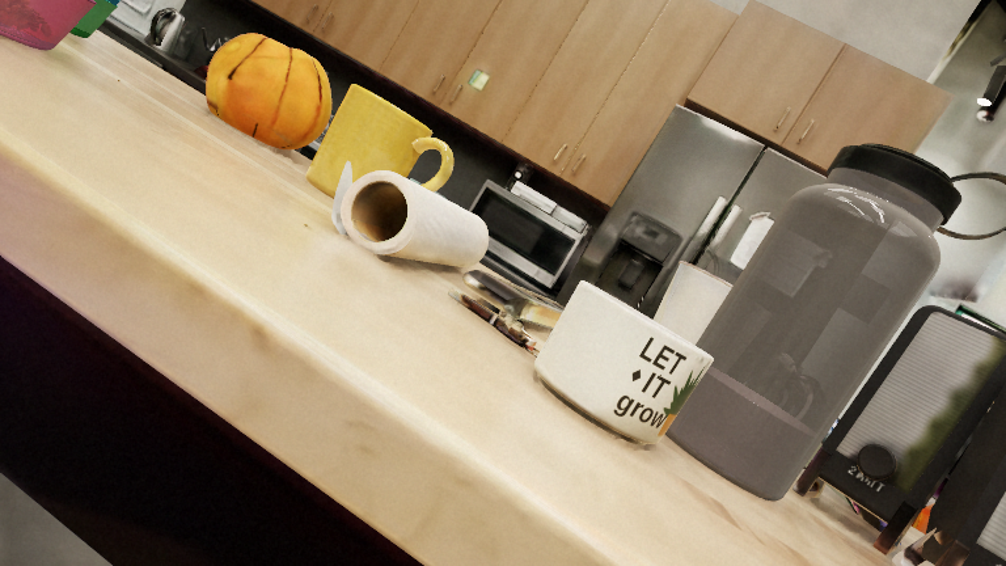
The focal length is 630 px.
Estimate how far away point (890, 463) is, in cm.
42.6
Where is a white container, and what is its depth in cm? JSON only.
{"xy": [588, 375], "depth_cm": 30.3}
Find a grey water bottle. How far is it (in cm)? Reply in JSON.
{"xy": [760, 370], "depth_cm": 35.6}
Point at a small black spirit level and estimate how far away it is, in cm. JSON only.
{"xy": [497, 287], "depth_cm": 45.3}
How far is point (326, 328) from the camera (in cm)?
22.0
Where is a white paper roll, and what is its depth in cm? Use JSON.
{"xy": [442, 226], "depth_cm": 46.0}
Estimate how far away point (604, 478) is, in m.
0.234
